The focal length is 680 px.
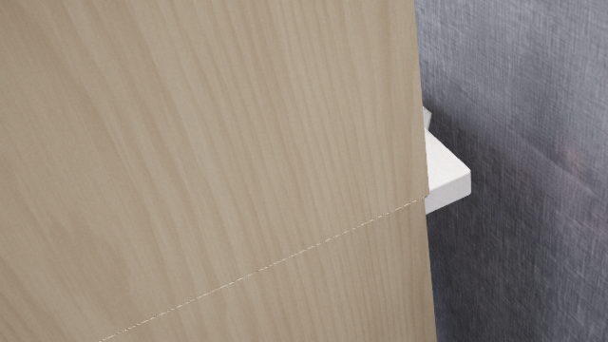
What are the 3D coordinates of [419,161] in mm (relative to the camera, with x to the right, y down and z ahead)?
(68, -6, 398)

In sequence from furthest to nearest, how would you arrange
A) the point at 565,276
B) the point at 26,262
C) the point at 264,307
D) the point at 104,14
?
the point at 565,276 > the point at 264,307 > the point at 26,262 > the point at 104,14

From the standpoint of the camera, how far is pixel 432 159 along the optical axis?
443 mm

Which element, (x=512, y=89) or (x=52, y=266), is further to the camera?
(x=512, y=89)

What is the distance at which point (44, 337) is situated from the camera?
1.164 ft

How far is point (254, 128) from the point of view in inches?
13.36

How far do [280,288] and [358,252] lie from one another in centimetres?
5.3

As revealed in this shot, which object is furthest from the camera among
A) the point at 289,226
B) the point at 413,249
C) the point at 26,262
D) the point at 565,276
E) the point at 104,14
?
the point at 565,276

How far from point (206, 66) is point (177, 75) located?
0.046 feet

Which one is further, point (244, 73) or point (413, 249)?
point (413, 249)

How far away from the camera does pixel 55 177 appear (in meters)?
0.309

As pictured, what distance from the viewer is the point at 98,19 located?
280mm

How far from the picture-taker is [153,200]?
13.29 inches

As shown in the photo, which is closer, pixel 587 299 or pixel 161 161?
pixel 161 161

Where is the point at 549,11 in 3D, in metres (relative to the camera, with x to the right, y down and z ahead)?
(0.155, -0.101, 0.427)

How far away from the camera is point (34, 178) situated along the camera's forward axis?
1.002 feet

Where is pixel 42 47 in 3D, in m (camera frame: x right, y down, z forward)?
(-0.107, -0.050, 0.277)

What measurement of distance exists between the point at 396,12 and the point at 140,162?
5.76 inches

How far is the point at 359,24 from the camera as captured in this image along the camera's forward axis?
0.332m

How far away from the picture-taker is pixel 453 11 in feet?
1.756

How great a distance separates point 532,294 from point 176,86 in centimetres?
41.5

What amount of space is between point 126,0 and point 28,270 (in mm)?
143

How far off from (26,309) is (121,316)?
0.164ft
